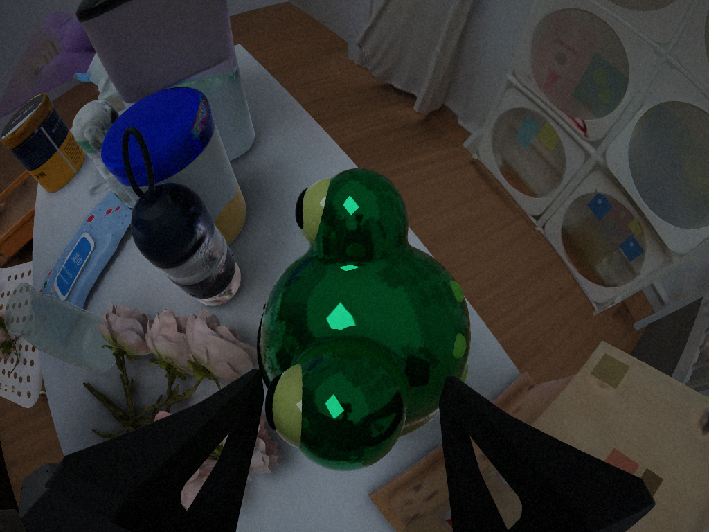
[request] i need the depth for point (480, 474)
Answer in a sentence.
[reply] Point (480, 474) is at a depth of 0.080 m.
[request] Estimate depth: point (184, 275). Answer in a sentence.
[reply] The camera sees point (184, 275) at a depth of 0.282 m.
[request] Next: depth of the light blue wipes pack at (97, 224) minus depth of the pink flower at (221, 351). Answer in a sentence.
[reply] The light blue wipes pack at (97, 224) is farther from the camera than the pink flower at (221, 351) by 0.122 m.
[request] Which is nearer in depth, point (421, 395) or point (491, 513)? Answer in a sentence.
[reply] Of point (421, 395) and point (491, 513), nearest the camera position is point (491, 513).
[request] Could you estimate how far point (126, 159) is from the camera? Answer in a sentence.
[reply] Looking through the camera, point (126, 159) is about 0.196 m away.
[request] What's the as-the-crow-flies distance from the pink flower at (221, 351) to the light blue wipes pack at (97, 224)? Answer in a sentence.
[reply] Between the pink flower at (221, 351) and the light blue wipes pack at (97, 224), the distance is 0.341 m.
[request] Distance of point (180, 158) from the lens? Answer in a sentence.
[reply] The depth at point (180, 158) is 0.259 m.
